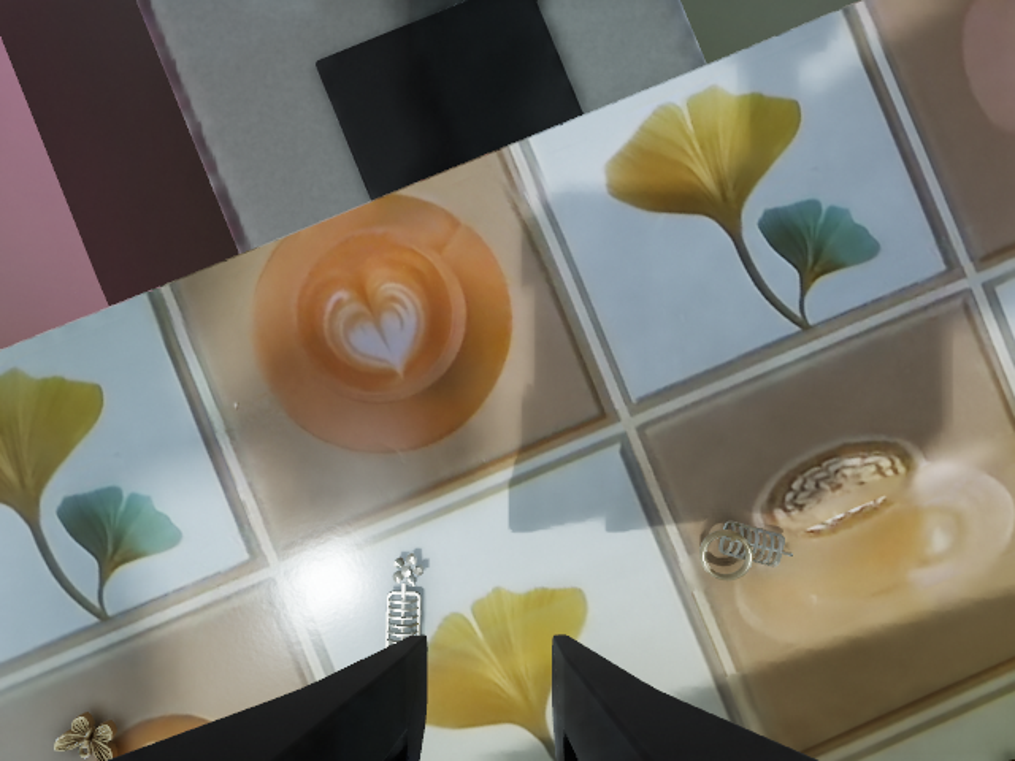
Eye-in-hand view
- depth from camera for the small gold ring @ <727, 577>
Options: 8.2 in | 4.3 in
- 4.3 in
- Looking at the small gold ring @ <727, 577>, how wide is it?
- 0.5 in
- how far away is the silver hair clip @ <411, 579> from the camera in this shot
Options: 1.0 in | 2.0 in | 4.4 in | 0.4 in
- 4.4 in
